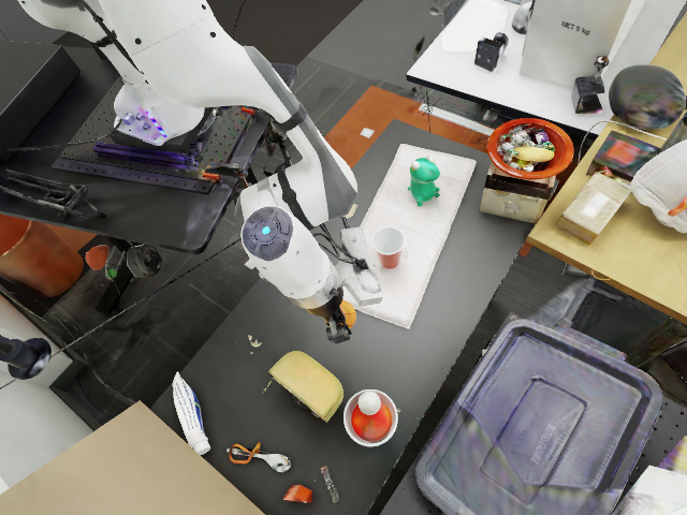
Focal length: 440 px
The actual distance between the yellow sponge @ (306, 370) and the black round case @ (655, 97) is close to 107.7 centimetres.
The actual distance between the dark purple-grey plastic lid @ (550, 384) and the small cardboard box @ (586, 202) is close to 46.9 centimetres.
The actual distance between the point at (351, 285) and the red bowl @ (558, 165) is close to 55.6 centimetres.
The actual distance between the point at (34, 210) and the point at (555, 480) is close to 122.0 centimetres.
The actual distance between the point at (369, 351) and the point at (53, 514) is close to 61.2 centimetres.
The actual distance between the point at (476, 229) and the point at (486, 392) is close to 44.1 centimetres.
